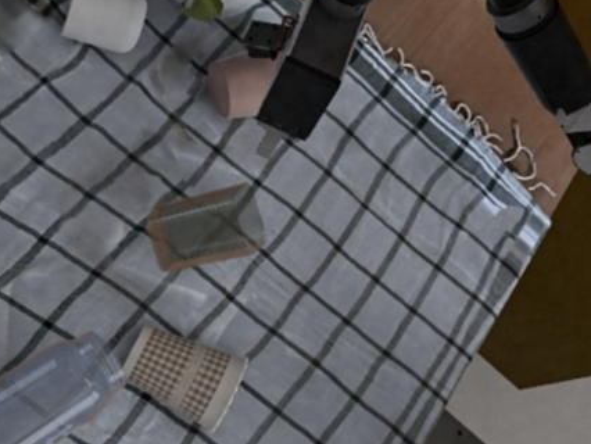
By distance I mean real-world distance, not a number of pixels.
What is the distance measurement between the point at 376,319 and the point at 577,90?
1.111 ft

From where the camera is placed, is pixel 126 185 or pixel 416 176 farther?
pixel 416 176

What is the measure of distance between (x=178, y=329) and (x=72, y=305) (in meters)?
0.097

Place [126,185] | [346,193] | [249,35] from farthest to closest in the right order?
[346,193] → [126,185] → [249,35]

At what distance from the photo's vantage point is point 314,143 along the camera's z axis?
0.929 meters

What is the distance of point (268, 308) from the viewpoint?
854mm

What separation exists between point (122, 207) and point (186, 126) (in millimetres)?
110

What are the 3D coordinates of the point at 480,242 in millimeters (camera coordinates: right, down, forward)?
(215, 23, 973)

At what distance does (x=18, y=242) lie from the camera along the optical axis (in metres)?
0.784

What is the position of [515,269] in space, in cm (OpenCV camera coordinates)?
(25.9, 5.6, 98.1)

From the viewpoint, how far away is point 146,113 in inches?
34.06

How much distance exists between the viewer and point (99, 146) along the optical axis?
837 mm

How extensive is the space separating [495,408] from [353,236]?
102.4 cm

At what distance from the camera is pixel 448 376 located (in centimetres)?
90.8

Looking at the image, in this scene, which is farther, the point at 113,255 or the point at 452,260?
the point at 452,260

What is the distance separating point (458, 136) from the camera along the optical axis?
1.004m

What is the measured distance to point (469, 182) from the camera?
3.248 ft
